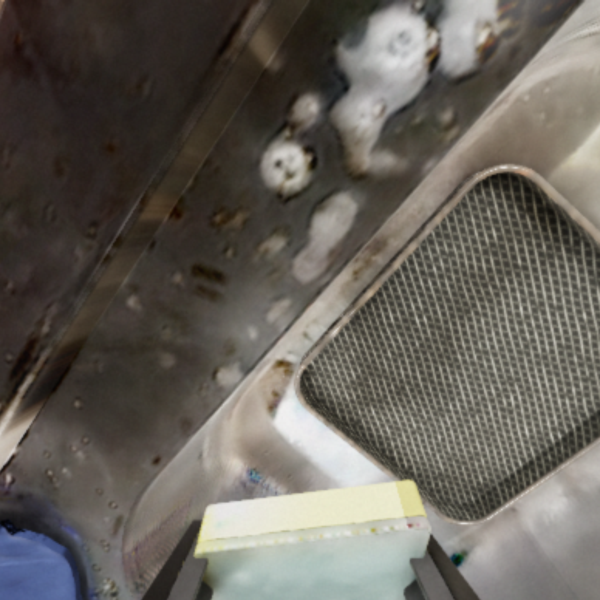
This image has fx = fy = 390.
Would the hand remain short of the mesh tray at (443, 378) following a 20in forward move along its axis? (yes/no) no
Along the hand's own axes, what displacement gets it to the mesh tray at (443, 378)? right by 4.9in / up by 1.6in / forward by 6.9in
